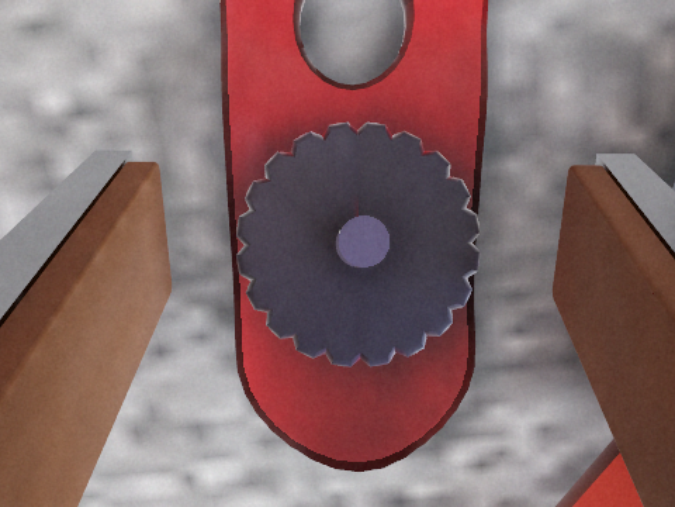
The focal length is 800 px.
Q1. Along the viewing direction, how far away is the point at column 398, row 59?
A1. 89 mm

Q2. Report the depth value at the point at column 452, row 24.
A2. 86 mm

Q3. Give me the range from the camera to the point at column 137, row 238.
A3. 73 mm

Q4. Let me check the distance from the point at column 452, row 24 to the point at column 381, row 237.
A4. 27 mm

